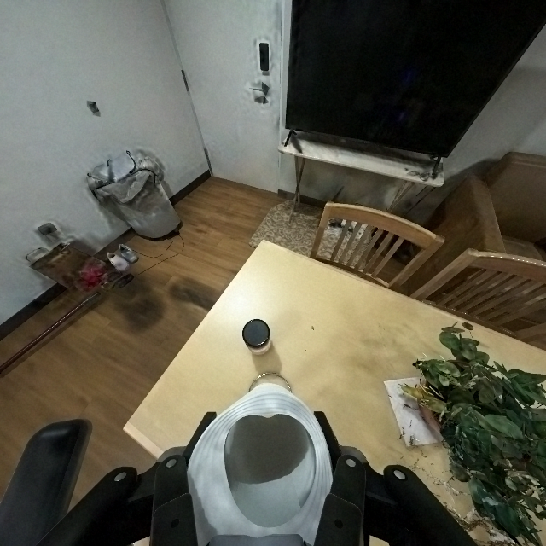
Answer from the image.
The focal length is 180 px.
1. The dining chair at (x=386, y=223) is how far from the camera? Roughly is fine. Use a full sentence.
The camera depth at the dining chair at (x=386, y=223) is 30 inches.
2. Could you estimate how far the green plant at (x=511, y=459) is from the camera? Roughly is fine. Use a full sentence.
The estimated depth of the green plant at (x=511, y=459) from the camera is 12 inches.
3. Could you estimate how much farther the spot at (x=470, y=282) is from the camera than the spot at (x=403, y=470)? Roughly is fine. Use a full sentence.
Taking the spot at (x=403, y=470) as the reference, the spot at (x=470, y=282) is farther away by 26 inches.
4. Find the depth of the spot at (x=482, y=288). Roughly is fine. Use a full sentence.
From the viewpoint of this photo, the spot at (x=482, y=288) is 30 inches away.
5. Which is the far one, the spot at (x=148, y=361) or the spot at (x=490, y=506)? Use a full sentence.
Between the spot at (x=148, y=361) and the spot at (x=490, y=506), the more distant from the lens is the spot at (x=148, y=361).
6. Which one's further back, the spot at (x=382, y=84) or the spot at (x=378, y=243)? Use a full sentence.
Between the spot at (x=382, y=84) and the spot at (x=378, y=243), the one lying at greater depth is the spot at (x=378, y=243).
7. Please estimate how far the green plant at (x=511, y=459) lies from the dining chair at (x=386, y=223). Roughly is fine. Use a full sentence.
As the crow flies, the green plant at (x=511, y=459) to the dining chair at (x=386, y=223) is 28 inches.
8. What is the Euclidean distance between the spot at (x=148, y=361) and the spot at (x=482, y=288)? Roughly is fine. Use a full sentence.
The spot at (x=148, y=361) and the spot at (x=482, y=288) sit about 72 inches from each other.
